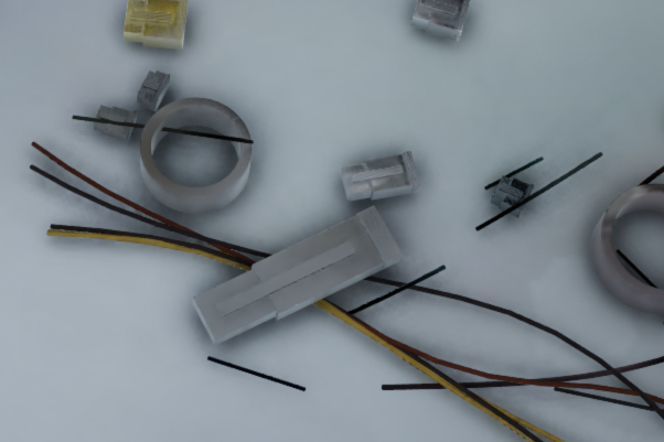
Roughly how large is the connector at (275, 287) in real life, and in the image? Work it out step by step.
Real span ≈ 8.2 cm
Edges: (203, 323), (389, 232)
Span in the image = √((389 - 203)² + (323 - 232)²) = 207 px
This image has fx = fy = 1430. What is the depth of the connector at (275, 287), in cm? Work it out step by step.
Distance = focal length · real span / span in the image = 1430 · 8.2 / 207 = 56.6 cm
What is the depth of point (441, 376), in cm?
55.6
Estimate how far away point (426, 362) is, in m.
0.558
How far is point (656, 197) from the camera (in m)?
0.582
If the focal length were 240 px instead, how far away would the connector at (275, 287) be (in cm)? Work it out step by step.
Distance = focal length · real span / span in the image = 240 · 8.2 / 207 = 9.5 cm
